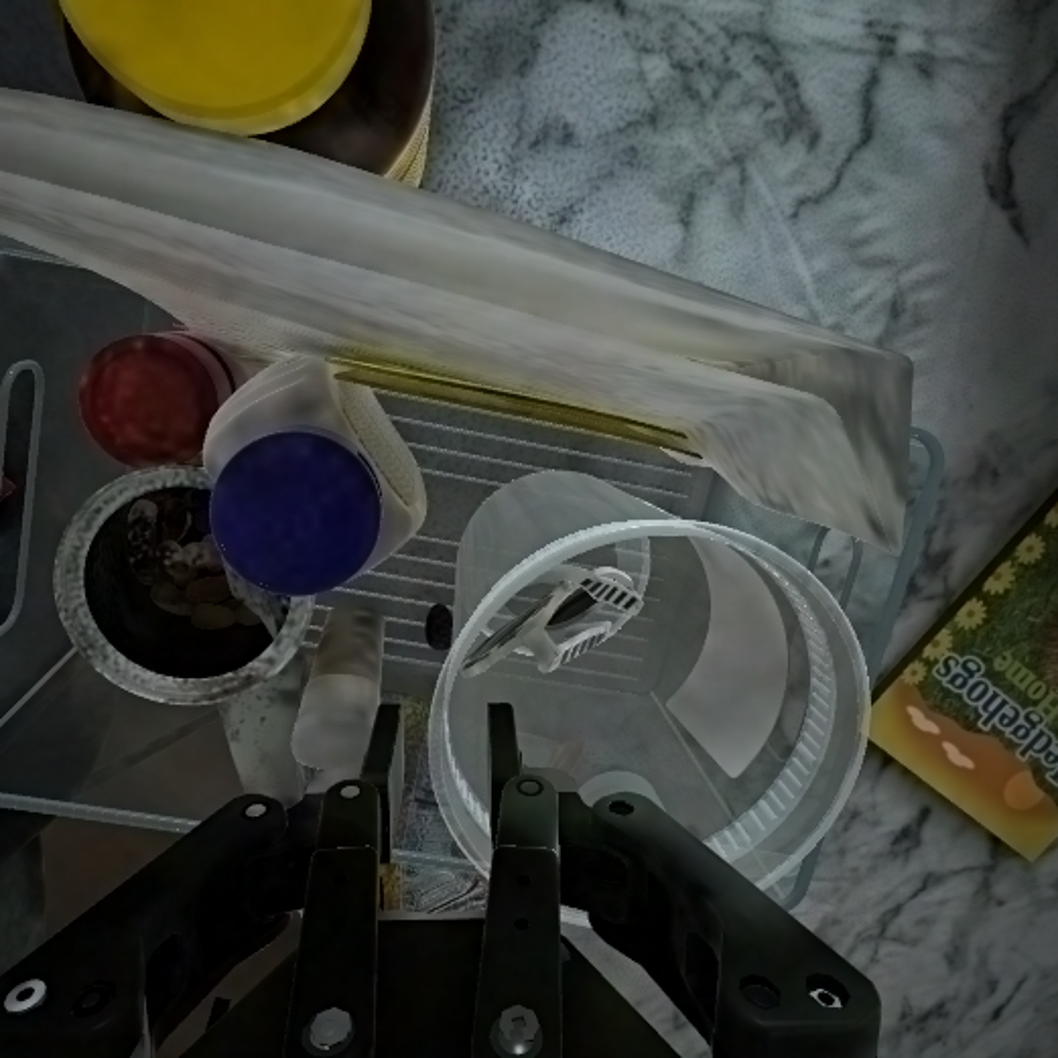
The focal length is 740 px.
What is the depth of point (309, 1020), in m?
0.10
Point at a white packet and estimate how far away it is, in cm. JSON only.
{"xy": [524, 291], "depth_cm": 12.2}
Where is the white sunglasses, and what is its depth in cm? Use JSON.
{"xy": [533, 626], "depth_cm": 21.8}
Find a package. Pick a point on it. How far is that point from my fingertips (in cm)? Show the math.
Where the fingertips would meet: at (447, 735), depth ≈ 20.2 cm
Package: at (486, 405), depth ≈ 15.4 cm
Forward = object depth - fingertip depth = 15.4 - 20.2 = -4.8 cm
Right of the fingertips ≈ 0.9 cm
Down from the fingertips ≈ -8.6 cm
Straight-line distance = √(forward² + right² + down²) = √((-4.8)² + 0.9² + (-8.6)²) = 9.9 cm
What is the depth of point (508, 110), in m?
0.29
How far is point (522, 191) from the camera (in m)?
0.29
